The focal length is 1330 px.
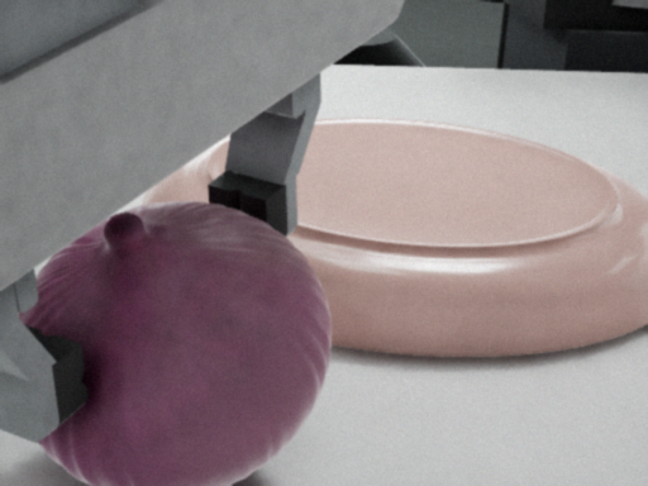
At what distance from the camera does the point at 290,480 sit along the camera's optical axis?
32.6 centimetres

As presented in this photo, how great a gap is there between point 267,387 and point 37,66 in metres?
0.093

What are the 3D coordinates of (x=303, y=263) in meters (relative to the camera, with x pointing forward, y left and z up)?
(0.313, 0.005, -0.005)

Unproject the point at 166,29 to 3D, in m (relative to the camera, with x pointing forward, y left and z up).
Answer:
(0.262, 0.031, 0.042)

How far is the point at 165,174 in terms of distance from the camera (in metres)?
0.275

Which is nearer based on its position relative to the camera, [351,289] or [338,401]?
[338,401]

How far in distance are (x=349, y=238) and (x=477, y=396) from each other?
2.72 inches

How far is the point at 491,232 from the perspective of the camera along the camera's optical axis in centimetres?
43.3

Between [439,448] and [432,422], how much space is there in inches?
0.56

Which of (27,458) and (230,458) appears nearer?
(230,458)

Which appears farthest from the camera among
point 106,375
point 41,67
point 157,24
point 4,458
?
point 4,458

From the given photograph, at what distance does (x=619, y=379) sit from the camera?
0.391 meters

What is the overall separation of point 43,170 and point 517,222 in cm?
23.4

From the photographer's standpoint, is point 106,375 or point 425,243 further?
point 425,243

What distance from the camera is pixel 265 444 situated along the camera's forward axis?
11.61 inches

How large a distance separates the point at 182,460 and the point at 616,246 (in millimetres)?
198

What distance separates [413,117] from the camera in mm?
651

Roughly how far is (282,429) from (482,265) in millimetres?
130

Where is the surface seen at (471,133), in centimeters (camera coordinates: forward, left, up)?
(53.9, -6.0, 4.4)

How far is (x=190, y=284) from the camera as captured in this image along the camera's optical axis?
0.954 ft

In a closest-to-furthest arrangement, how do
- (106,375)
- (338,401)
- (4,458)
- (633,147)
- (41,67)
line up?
(41,67), (106,375), (4,458), (338,401), (633,147)

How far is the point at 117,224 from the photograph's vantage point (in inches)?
11.34

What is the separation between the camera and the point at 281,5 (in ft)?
0.976
